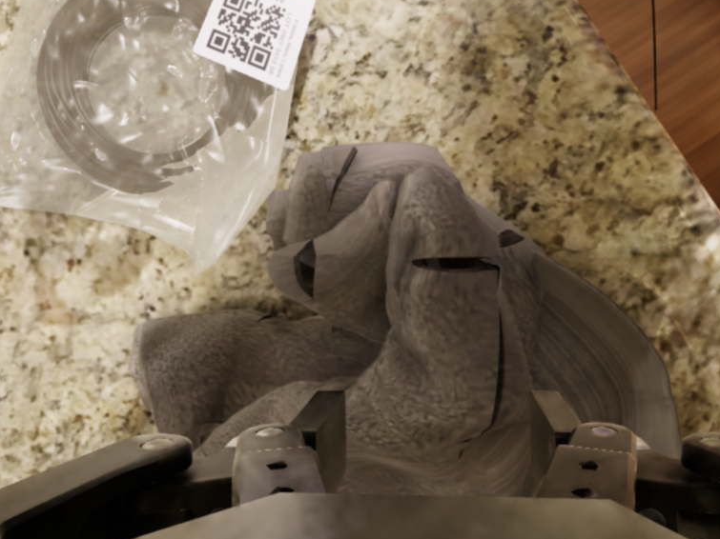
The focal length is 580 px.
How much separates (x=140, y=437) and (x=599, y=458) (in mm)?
81

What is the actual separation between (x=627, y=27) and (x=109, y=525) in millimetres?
1267

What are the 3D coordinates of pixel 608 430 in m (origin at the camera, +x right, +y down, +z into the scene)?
(0.046, 0.030, 0.103)

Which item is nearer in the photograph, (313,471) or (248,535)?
(248,535)

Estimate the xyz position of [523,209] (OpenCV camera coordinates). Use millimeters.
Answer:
(95, -35, 322)

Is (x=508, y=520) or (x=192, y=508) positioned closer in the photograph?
(x=508, y=520)

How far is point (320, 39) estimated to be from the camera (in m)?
0.34

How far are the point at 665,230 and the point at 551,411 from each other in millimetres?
230

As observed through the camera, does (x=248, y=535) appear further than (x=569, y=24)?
No

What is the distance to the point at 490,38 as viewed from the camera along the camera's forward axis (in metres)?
0.32

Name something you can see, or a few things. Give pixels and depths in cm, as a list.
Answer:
- clear plastic bag [167,51]: 33.7 cm

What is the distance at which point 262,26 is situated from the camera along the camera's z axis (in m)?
0.32

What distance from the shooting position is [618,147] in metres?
0.31

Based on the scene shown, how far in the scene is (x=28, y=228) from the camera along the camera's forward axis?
37.2 cm

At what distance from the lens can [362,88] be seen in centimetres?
33.5

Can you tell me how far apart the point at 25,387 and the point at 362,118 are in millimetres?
255

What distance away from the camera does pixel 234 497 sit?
0.08m

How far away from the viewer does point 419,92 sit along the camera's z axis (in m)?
0.33
